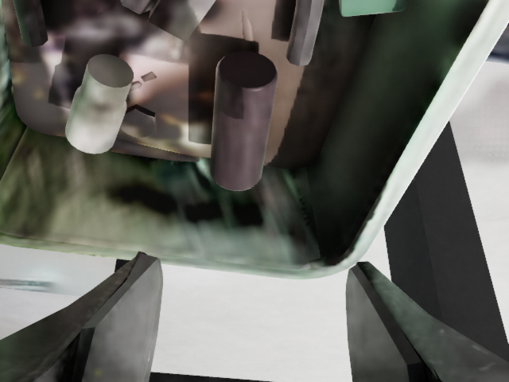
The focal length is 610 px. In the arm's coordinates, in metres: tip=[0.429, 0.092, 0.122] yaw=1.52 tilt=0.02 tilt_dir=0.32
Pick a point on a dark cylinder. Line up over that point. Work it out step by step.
Dark cylinder: at (250, 74)
Spot straight below the gripper: (255, 106)
Error right in the image ≈ -0.002 m
Error up in the image ≈ 0.006 m
Image right, in the arm's axes = (cos(yaw), sin(yaw)) = (cos(1.52), sin(1.52)) = (0.051, 0.999)
Image up, in the arm's axes = (-sin(yaw), cos(yaw)) = (-0.999, 0.051)
Move = error right × image right + error up × image up = -0.002 × (0.051, 0.999) + 0.006 × (-0.999, 0.051) = (-0.006, -0.002) m
Target = tip + move = (0.429, 0.092) + (-0.006, -0.002) = (0.423, 0.090) m
Length of the move = √((-0.006)² + (-0.002)²) = 0.006 m
Lined up to begin with (within 0.02 m)? 0.006 < 0.02, so yes
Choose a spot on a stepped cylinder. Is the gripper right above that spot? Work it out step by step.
Stepped cylinder: at (87, 111)
Spot straight below the gripper: (255, 106)
Error right in the image ≈ -0.050 m
Error up in the image ≈ -0.007 m
Image right, in the arm's axes = (cos(yaw), sin(yaw)) = (cos(1.52), sin(1.52)) = (0.051, 0.999)
Image up, in the arm's axes = (-sin(yaw), cos(yaw)) = (-0.999, 0.051)
Move = error right × image right + error up × image up = -0.050 × (0.051, 0.999) + (-0.007) × (-0.999, 0.051) = (0.004, -0.050) m
Target = tip + move = (0.429, 0.092) + (0.004, -0.050) = (0.433, 0.042) m
Length of the move = √(0.004² + (-0.050)²) = 0.050 m
Lined up (within 0.02 m)? 0.050 ≥ 0.02, so no
